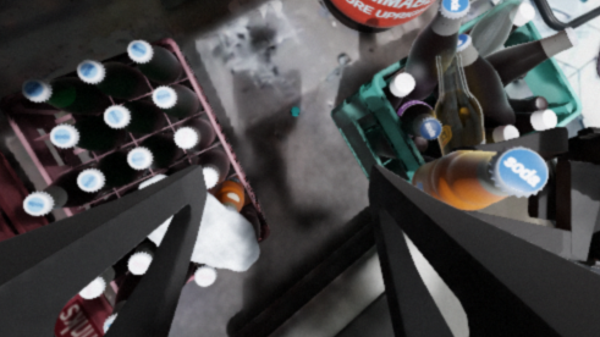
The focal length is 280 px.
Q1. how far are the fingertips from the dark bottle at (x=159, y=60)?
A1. 14.6 in

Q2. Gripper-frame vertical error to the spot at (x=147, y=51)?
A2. down: 0.8 in

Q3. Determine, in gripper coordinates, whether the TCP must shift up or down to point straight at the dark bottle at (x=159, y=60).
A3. down

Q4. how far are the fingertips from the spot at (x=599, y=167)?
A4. 9.4 in

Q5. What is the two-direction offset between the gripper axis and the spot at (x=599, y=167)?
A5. right: 8.6 in; down: 2.2 in

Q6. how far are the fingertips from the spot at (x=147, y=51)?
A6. 13.5 in

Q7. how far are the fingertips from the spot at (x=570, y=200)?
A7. 8.8 in

